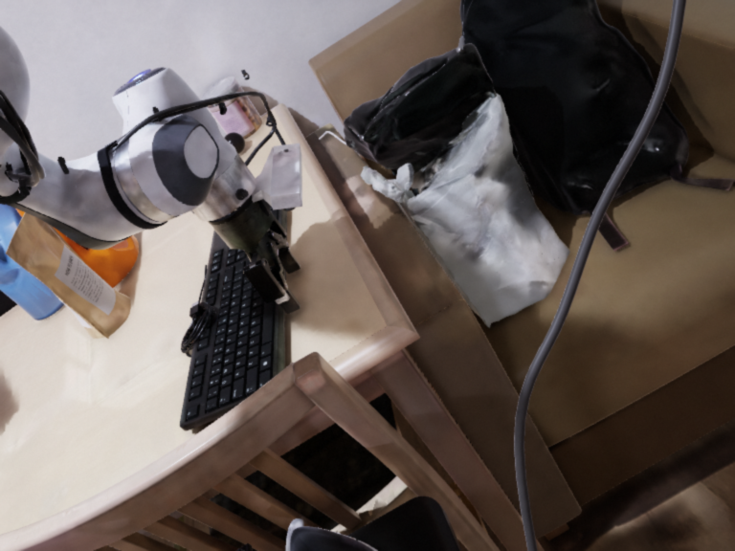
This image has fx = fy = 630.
Question: Identify whichever of point (722,69) and point (362,148) lies farther from the camera.
Answer: My answer is point (362,148).

Question: Identify whichever of the white plastic bag at pixel (502,215) and point (612,491) lies farther from the camera.
Answer: My answer is point (612,491).

Question: Identify whichever of point (115,351) and point (307,148) lies farther from the camera.
Answer: My answer is point (307,148).

Question: Identify whichever of point (96,19) and point (622,53) lies farther from the camera.
Answer: My answer is point (96,19).

